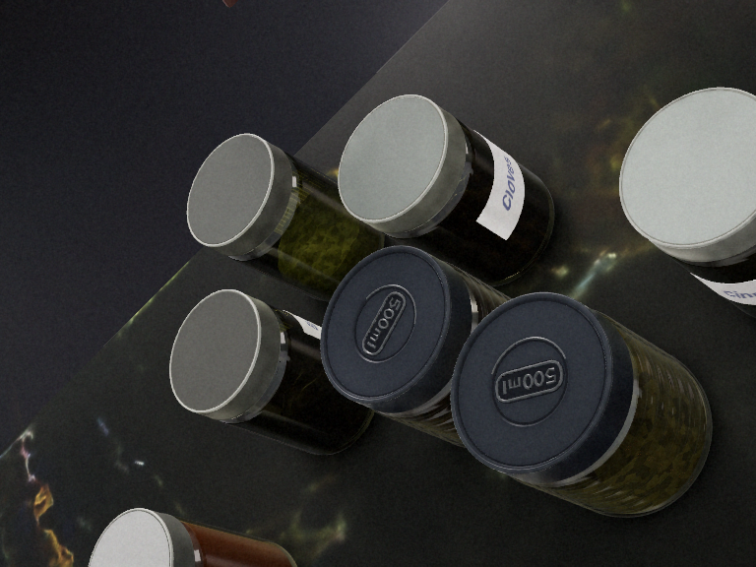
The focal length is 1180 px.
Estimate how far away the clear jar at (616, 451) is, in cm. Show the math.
Physical size ≈ 8.6 cm
Edge pixels: (588, 508), (667, 352)
Size in pixels = √((667 - 588)² + (508 - 352)²) = 175 px
Distance from the camera = focal length · physical size / size in pixels = 1180 · 8.6 / 175 = 58.0 cm
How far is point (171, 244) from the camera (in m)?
2.239
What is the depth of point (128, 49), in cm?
258.4
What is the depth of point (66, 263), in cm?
247.3
